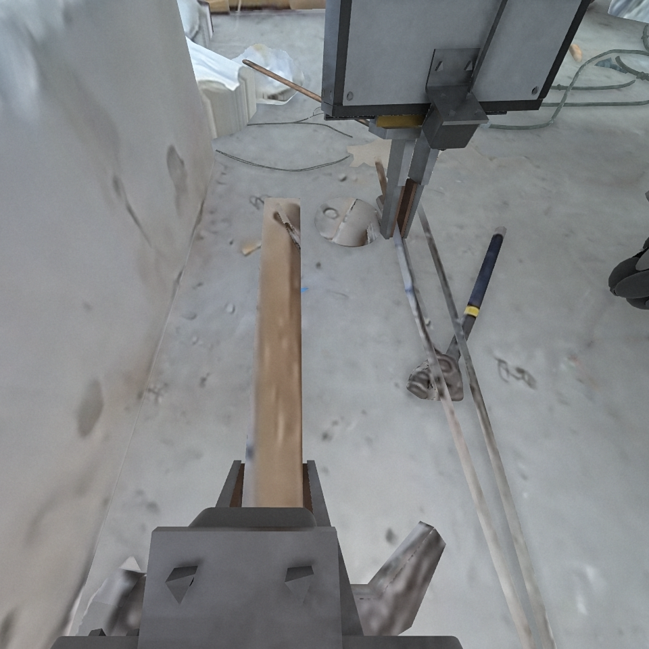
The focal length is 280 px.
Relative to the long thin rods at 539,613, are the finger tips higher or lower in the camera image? Higher
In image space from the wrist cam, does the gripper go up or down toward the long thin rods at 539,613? Down
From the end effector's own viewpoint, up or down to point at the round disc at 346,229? Up
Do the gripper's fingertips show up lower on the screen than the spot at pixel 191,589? No
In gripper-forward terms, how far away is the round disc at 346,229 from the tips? About 7.9 inches
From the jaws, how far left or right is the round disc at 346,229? 2.9 inches right
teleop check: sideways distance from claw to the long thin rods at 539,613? 6.2 inches right
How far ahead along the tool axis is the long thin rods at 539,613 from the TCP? About 0.7 inches
